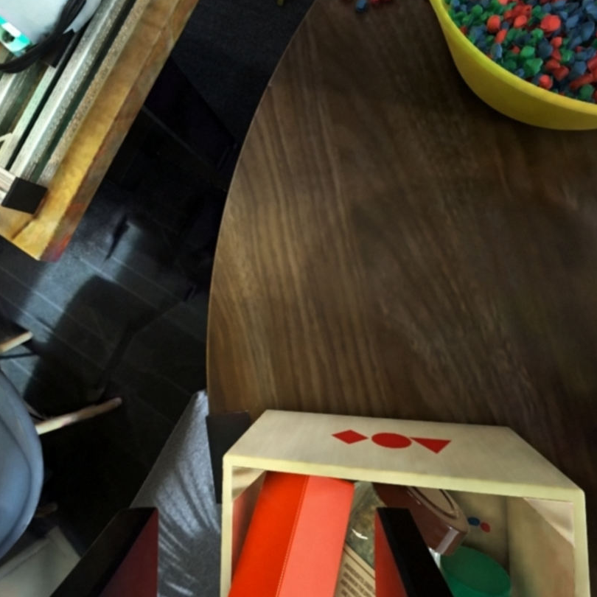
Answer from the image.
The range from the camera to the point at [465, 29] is 15.5 cm.
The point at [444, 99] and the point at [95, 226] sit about 160.0 cm from each other.
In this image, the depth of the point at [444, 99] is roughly 19.2 cm.
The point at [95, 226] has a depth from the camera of 145.5 cm.
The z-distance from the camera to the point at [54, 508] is 146.0 cm.
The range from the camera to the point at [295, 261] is 20.8 cm.
